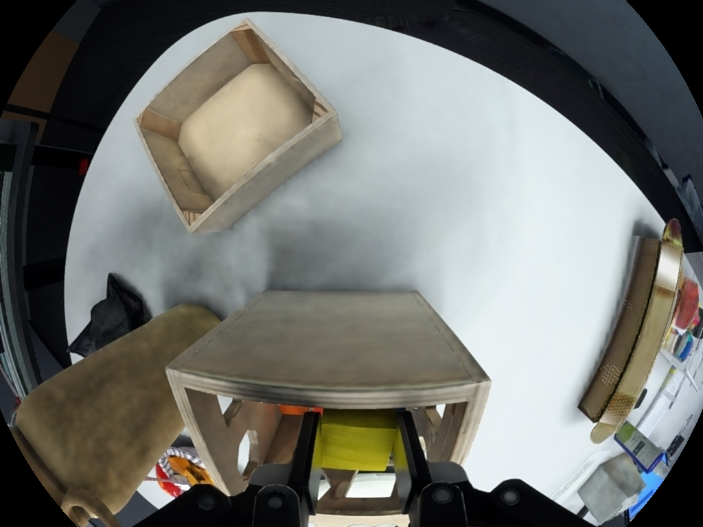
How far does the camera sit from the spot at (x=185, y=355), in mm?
102 mm
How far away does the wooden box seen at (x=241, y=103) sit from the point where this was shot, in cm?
19.8 cm
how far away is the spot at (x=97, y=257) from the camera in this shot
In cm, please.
23.1 cm
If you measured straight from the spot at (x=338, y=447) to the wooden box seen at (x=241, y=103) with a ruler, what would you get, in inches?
10.5 in
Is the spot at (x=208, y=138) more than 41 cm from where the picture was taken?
no
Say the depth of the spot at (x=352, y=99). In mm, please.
200 mm
